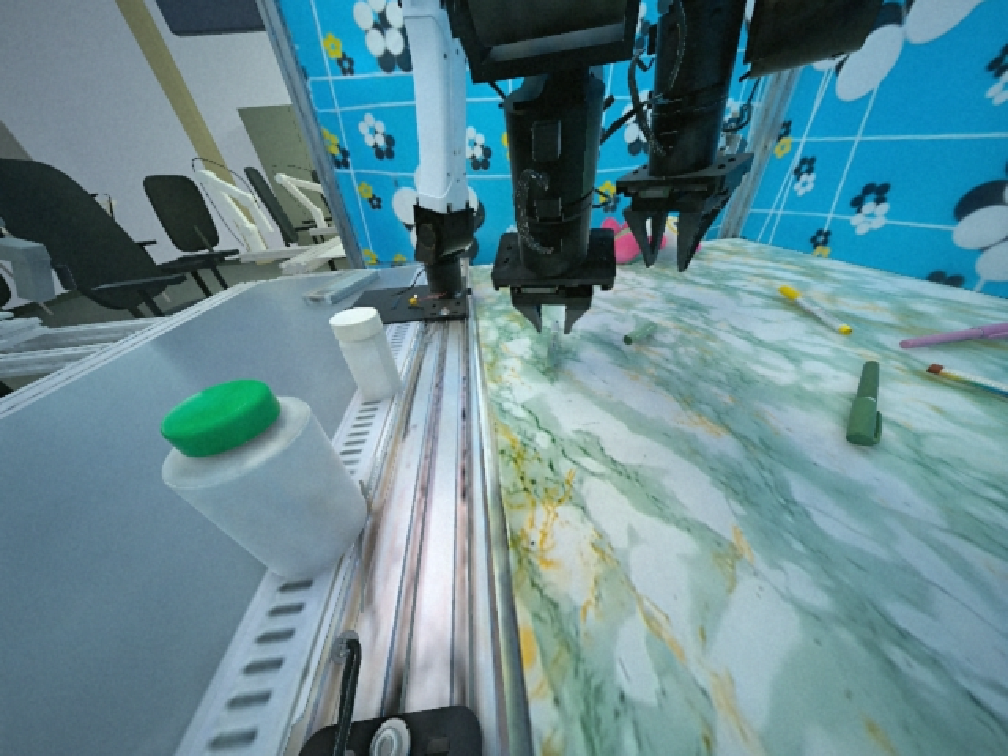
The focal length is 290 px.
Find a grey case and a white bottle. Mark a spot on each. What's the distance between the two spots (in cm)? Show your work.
Grey case: pixel (331, 295), depth: about 54.5 cm
White bottle: pixel (374, 361), depth: about 27.6 cm
Gap in the image plane: about 24.3 cm
Depth gap = 54.5 - 27.6 = 26.9 cm
Distance = sqrt(gap in the image plane^2 + depth gap^2) = sqrt(24.3^2 + 26.9^2) = 36.3 cm
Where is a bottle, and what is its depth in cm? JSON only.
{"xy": [298, 536], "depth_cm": 15.2}
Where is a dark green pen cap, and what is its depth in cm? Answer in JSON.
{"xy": [865, 422], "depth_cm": 21.7}
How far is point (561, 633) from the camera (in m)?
0.14
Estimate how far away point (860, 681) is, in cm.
12.3
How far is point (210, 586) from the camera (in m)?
0.17
